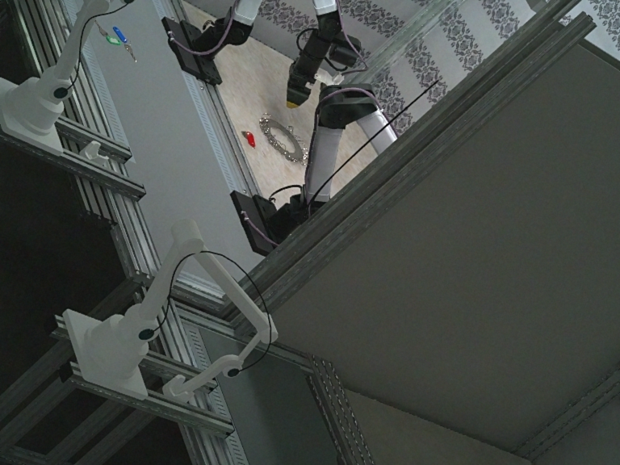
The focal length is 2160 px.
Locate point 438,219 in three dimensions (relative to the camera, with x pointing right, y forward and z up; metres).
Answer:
(0.269, 4.505, 0.028)

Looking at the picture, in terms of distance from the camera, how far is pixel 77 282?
583.5cm

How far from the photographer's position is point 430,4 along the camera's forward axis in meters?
5.928

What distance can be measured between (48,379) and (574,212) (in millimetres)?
1501

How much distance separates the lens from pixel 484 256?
15.271 ft

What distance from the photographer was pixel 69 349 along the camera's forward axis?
4.518 m

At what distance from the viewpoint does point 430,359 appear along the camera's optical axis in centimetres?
488.2

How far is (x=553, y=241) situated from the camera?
15.407 ft

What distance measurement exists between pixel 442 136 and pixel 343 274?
0.417 meters

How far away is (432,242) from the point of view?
179.45 inches

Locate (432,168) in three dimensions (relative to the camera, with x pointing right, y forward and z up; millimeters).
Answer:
(245, 4321, 129)

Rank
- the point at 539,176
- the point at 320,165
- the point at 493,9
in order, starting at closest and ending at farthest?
the point at 539,176, the point at 320,165, the point at 493,9

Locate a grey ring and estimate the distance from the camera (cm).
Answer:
[297, 154], 538.9 cm

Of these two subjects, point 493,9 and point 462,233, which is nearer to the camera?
point 462,233

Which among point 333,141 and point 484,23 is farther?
point 484,23

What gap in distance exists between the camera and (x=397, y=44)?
5.963 meters

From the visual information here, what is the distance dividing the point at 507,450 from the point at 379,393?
51.0cm

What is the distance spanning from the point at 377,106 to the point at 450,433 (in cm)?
79.0
